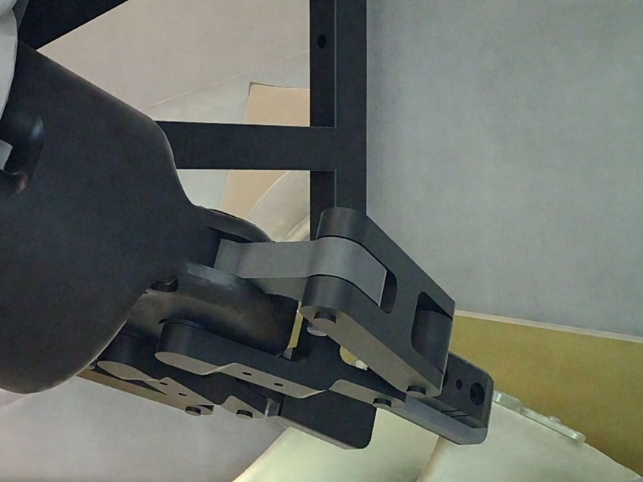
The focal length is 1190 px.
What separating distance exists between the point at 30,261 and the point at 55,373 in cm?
3.2

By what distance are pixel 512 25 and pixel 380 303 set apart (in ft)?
1.15

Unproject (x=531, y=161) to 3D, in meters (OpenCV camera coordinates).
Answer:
(0.104, -0.040, 0.591)

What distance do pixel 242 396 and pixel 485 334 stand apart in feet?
0.73

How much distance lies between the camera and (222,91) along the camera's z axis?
5.385 feet

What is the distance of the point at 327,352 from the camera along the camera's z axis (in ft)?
1.00

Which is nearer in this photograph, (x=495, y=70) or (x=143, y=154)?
(x=143, y=154)

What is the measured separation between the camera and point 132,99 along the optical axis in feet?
7.37

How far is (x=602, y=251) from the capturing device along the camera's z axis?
1.829 feet

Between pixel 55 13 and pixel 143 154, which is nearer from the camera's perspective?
pixel 143 154

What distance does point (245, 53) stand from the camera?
6.373ft

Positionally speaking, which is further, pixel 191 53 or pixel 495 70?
pixel 191 53

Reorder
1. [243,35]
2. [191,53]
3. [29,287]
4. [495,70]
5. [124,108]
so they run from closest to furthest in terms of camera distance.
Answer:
1. [29,287]
2. [124,108]
3. [495,70]
4. [243,35]
5. [191,53]

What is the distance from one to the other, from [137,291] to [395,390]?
82 millimetres

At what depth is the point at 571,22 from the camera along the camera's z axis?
567 mm

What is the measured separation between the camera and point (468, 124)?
2.051 feet

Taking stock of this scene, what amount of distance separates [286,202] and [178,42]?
1.31 m

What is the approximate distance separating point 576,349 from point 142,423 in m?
0.19

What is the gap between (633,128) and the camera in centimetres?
54.1

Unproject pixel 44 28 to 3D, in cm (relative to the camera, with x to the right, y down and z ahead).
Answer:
(-7.0, -5.4, 30.3)

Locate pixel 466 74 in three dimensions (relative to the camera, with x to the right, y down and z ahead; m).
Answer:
(0.076, -0.088, 0.625)

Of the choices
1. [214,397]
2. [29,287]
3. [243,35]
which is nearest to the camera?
[29,287]

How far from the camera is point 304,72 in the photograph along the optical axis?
1637mm
